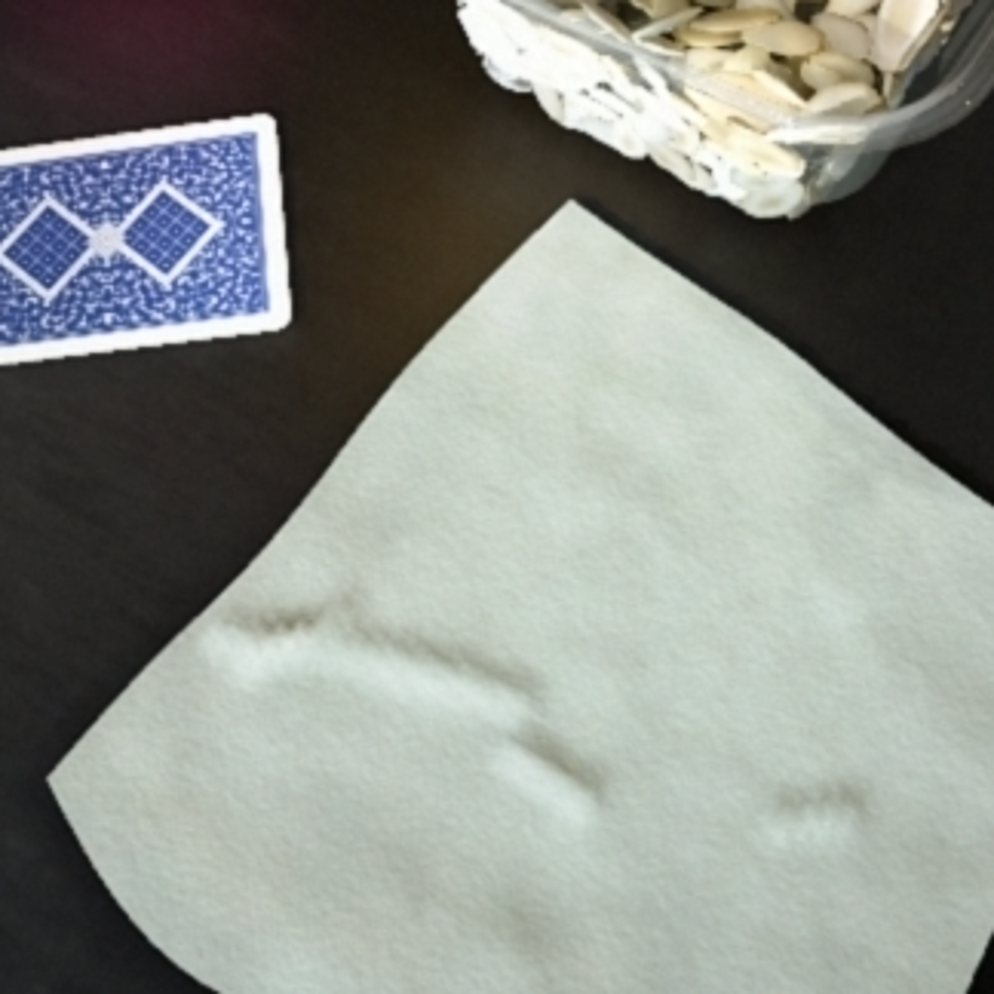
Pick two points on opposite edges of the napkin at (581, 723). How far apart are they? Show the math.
Physical size ≈ 16.4 cm
Edge pixels: (285, 522), (969, 986)
Size in pixels = √((969 − 285)² + (986 − 522)²) = 827 px
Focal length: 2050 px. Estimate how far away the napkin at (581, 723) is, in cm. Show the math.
Depth = focal length × physical size ÷ size in pixels = 2050 × 16.4 ÷ 827 = 40.7 cm
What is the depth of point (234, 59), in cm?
53.2
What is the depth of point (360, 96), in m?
0.519
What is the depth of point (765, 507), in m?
0.441
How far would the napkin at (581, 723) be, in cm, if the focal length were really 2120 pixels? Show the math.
Depth = focal length × physical size ÷ size in pixels = 2120 × 16.4 ÷ 827 = 42.0 cm
